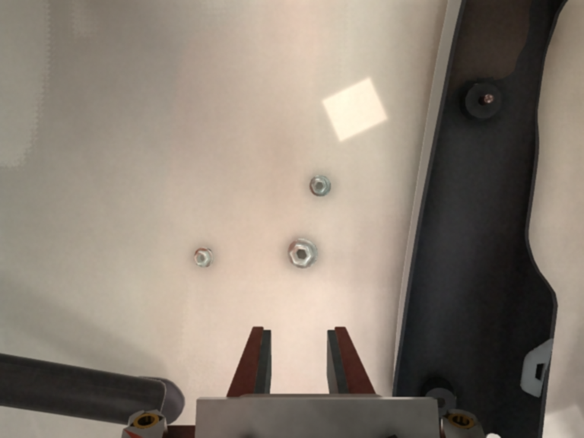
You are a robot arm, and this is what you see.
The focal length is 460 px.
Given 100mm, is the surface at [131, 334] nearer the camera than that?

no

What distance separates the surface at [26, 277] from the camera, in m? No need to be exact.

0.33m from the camera.

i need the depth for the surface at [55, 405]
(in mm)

Approximately 278mm.

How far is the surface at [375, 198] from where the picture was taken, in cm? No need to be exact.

About 29cm.

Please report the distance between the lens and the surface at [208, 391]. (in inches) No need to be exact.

Roughly 12in from the viewpoint.

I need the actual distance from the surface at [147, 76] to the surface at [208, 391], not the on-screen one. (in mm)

Close to 216mm.

